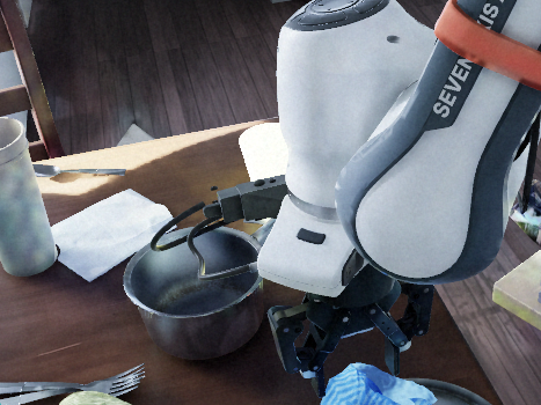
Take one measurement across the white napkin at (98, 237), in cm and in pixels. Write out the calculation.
Actual span ≈ 15.8 cm
Endpoints: (59, 260), (158, 204)
Span in the image = √((158 − 59)² + (260 − 204)²) = 114 px
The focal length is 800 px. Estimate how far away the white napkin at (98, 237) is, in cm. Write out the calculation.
Distance from the camera = focal length × actual span ÷ span in the image = 800 × 15.8 ÷ 114 = 110.9 cm
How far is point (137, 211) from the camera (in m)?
1.08
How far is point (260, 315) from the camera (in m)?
0.88
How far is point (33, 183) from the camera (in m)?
0.94
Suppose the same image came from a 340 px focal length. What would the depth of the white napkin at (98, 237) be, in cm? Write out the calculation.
Distance from the camera = focal length × actual span ÷ span in the image = 340 × 15.8 ÷ 114 = 47.1 cm
